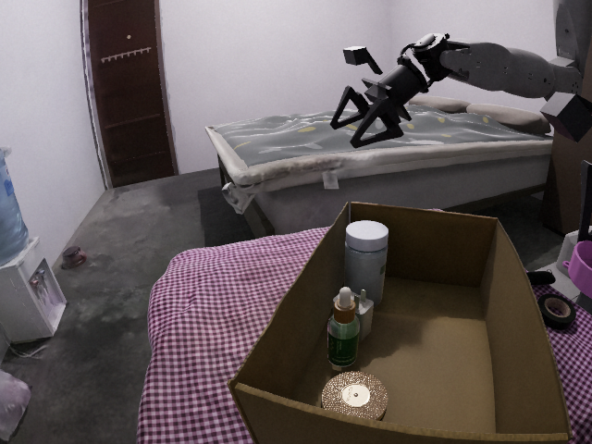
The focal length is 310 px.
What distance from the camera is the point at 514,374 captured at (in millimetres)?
193

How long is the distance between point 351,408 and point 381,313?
6.68 inches

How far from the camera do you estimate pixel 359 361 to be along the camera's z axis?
0.956ft

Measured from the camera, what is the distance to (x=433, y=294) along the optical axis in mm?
376

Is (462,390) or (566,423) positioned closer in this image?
(566,423)

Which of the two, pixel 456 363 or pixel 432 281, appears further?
pixel 432 281

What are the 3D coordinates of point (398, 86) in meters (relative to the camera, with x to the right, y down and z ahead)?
(0.159, -0.211, 0.428)

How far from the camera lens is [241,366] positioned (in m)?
0.177

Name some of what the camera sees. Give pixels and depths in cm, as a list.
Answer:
- black tape roll (551, 299): 30.9 cm
- green dropper bottle (340, 334): 26.4 cm
- black case (549, 279): 34.9 cm

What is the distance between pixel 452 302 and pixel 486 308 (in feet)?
0.153

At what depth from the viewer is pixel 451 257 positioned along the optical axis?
1.229 ft

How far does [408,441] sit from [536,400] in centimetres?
11.0

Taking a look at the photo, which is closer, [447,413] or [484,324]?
[447,413]

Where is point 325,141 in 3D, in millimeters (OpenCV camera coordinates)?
(102, -284, 1046)

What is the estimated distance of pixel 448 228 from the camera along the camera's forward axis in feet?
1.188

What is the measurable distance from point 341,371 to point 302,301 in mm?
90

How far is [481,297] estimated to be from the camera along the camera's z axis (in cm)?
35.5

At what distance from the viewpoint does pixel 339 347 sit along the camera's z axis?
0.891 ft
